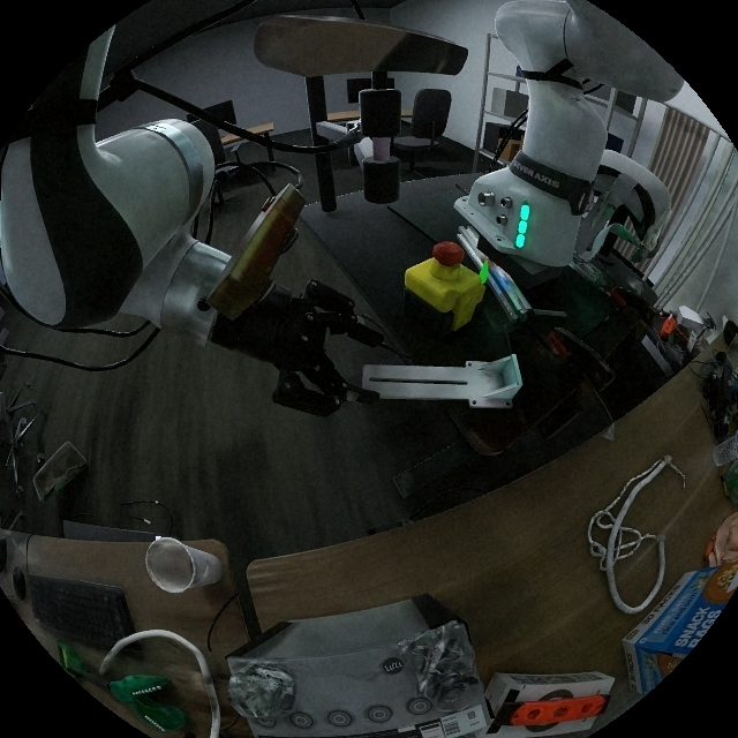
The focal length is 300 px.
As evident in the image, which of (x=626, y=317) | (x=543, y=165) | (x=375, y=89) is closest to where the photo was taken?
(x=375, y=89)

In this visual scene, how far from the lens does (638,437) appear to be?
0.457 m

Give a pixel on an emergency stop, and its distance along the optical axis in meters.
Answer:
(438, 302), 0.313 meters

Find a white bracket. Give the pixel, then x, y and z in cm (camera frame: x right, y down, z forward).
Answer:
(489, 386), at (13.7, 2.0, 31.6)

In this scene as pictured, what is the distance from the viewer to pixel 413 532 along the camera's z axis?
411mm

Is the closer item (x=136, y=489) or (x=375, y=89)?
(x=375, y=89)

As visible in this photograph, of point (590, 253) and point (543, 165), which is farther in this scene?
point (590, 253)

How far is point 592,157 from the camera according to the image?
8.65 inches

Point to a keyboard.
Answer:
(121, 594)

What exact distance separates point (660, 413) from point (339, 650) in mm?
831

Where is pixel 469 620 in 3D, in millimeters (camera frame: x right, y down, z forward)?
(155, 388, 319)

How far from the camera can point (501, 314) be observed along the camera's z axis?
384 millimetres

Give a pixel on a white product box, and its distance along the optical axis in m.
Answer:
(497, 677), 0.240 m

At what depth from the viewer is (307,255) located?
72.08 inches

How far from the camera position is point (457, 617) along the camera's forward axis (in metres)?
0.213

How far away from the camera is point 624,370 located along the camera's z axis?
1020mm

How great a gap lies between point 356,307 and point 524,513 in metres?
1.297

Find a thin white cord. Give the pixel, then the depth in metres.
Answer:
(603,556), 0.318 metres

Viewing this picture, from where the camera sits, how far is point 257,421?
1.179 meters

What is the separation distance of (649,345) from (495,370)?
1.172 m

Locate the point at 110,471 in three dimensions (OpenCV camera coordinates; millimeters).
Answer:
(-1303, 514, 1018)

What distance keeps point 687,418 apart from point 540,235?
2.383 feet
